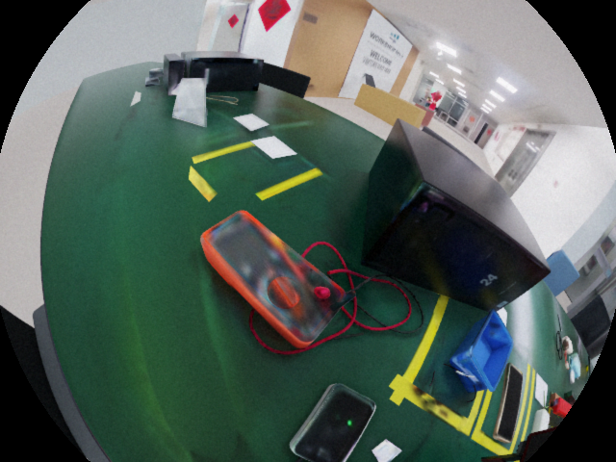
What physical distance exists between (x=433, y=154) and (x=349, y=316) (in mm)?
306

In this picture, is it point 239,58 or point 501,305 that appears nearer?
point 501,305

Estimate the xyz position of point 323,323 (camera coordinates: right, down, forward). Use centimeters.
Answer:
(1.7, 9.9, 21.8)

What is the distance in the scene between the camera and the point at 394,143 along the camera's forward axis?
0.41m

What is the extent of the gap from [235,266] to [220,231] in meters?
0.06

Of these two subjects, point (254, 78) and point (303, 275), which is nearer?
point (303, 275)

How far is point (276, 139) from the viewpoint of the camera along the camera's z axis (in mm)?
567

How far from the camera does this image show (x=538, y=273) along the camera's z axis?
245 mm

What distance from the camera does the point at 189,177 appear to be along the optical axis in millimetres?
381

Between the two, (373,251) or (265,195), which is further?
(265,195)

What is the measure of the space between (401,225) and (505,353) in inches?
13.31

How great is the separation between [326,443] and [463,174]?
45.6 cm

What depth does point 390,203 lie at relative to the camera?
31.5cm

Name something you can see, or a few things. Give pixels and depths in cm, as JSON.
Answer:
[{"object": "white paper slip", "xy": [281, 148], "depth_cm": 53.6}, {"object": "orange multimeter", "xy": [256, 255], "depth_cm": 25.7}, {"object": "black computer case", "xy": [431, 217], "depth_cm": 25.3}, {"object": "blue basket", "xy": [471, 357], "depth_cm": 22.2}]

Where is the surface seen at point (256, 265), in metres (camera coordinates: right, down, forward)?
(-0.060, 0.040, 0.248)

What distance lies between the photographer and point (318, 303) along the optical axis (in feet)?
0.76

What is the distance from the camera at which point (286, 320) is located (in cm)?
21.2

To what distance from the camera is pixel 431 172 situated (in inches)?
10.09
